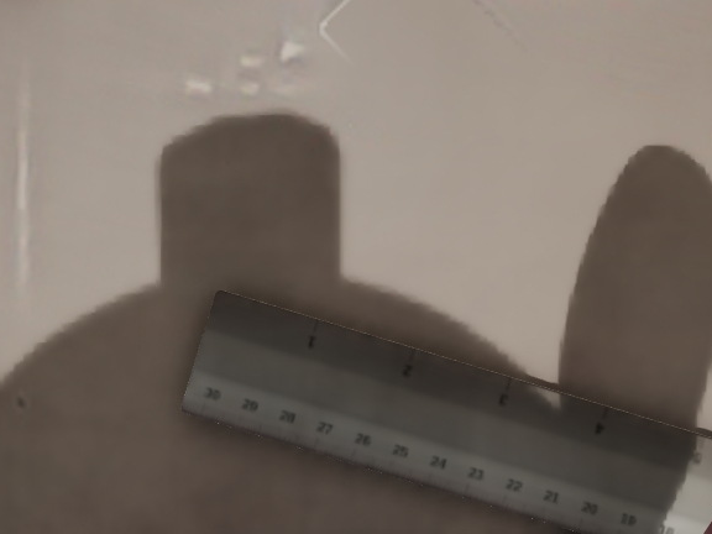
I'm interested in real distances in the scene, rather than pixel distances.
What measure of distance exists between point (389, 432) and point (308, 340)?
0.03m

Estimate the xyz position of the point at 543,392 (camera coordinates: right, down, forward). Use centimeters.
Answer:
(4.7, 3.2, 27.5)

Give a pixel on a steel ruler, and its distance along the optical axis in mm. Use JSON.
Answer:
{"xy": [496, 455], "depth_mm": 276}

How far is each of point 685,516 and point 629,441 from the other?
0.02 meters

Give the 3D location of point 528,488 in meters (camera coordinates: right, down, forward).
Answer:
(0.044, 0.056, 0.275)

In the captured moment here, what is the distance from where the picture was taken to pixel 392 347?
276mm

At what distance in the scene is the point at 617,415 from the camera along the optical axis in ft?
0.90

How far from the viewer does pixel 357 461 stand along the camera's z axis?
0.908 ft

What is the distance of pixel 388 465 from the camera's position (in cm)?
27.6

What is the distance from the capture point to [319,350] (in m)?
0.28

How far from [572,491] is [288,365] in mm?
79

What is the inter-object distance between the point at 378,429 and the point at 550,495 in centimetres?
4.7

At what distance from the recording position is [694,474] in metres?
0.27

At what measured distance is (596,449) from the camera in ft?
0.90

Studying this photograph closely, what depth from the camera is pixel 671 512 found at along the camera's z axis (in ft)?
0.90
